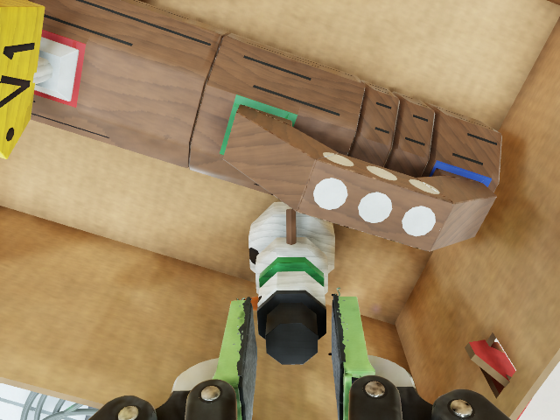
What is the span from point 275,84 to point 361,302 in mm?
131

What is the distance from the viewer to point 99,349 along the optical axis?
6.56 inches

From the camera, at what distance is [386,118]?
0.533 feet

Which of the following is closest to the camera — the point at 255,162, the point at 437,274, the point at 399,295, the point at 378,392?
the point at 378,392

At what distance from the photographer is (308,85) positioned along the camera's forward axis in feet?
0.523

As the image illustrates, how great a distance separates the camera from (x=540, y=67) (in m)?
0.189

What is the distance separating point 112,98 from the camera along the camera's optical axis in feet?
0.505

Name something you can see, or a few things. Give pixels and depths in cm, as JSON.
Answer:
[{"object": "brown toy", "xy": [266, 157], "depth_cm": 13.5}]

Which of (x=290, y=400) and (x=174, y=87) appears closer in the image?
(x=174, y=87)

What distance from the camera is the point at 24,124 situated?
0.139 m

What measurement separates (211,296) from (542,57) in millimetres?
173

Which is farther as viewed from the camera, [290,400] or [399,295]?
[399,295]

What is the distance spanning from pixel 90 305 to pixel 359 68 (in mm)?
145

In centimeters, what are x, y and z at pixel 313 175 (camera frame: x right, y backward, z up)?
(0.9, -12.5, 0.9)

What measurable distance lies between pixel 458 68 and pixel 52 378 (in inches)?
7.49

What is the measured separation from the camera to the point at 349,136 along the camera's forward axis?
0.157m

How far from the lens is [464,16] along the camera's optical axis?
187mm

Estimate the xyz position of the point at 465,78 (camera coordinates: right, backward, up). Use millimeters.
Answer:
(78, -197, 55)
